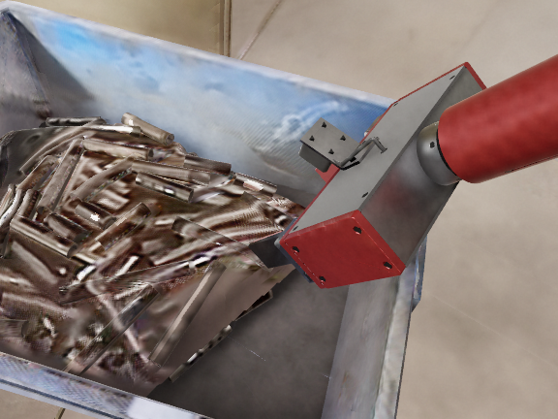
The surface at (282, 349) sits 53.3 centimetres from the camera.
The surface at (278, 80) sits 55.2 centimetres from the camera.
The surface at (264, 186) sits 59.9 centimetres from the camera.
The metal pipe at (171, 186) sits 53.3 centimetres from the camera.
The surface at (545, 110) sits 24.6 centimetres from the camera.
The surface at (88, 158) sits 56.8 centimetres from the camera.
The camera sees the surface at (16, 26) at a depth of 58.9 centimetres.
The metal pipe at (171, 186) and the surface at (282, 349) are 19.0 centimetres apart.
